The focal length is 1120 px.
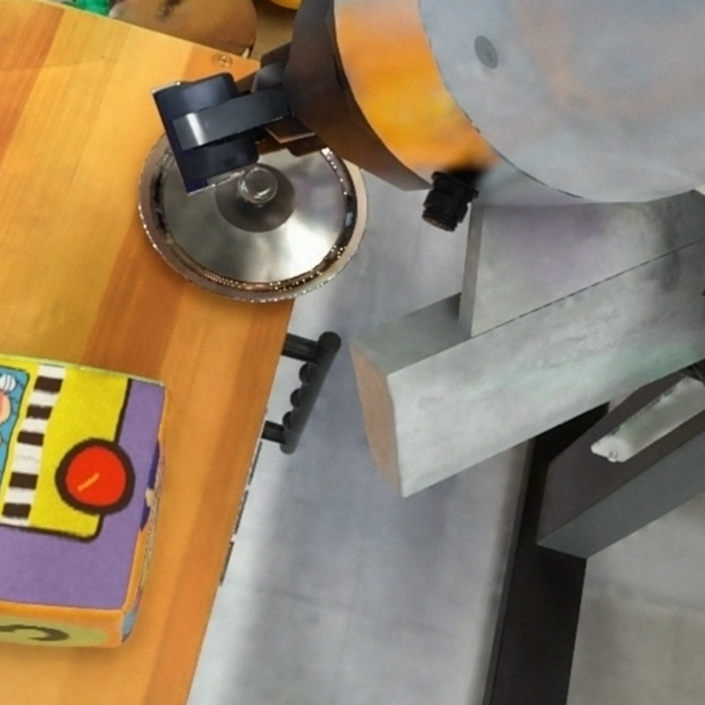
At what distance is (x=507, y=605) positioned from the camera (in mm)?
998

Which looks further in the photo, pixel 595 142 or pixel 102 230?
pixel 102 230

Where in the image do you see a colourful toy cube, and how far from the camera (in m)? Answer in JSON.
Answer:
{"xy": [38, 461], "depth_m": 0.355}

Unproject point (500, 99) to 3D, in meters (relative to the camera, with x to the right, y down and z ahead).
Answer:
(0.026, -0.045, 0.199)

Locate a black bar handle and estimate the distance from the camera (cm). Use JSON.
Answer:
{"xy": [288, 432], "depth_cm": 78.1}

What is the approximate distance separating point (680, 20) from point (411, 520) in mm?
932

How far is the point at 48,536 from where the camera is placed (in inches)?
13.66

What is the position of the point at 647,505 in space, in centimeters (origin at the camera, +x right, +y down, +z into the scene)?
(22.7, 11.8, 85.9)

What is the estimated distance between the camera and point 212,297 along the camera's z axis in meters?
0.475

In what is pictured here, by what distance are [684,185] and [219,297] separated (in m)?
0.290

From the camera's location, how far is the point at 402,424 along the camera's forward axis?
0.848ft

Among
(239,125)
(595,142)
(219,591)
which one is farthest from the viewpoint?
(219,591)

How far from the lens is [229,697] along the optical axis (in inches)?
37.99

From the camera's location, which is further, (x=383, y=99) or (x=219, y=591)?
(x=219, y=591)

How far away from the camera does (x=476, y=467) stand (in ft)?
3.551

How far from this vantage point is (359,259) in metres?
1.147

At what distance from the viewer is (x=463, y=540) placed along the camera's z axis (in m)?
1.052

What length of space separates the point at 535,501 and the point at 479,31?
882 millimetres

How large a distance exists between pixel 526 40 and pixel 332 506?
34.83 inches
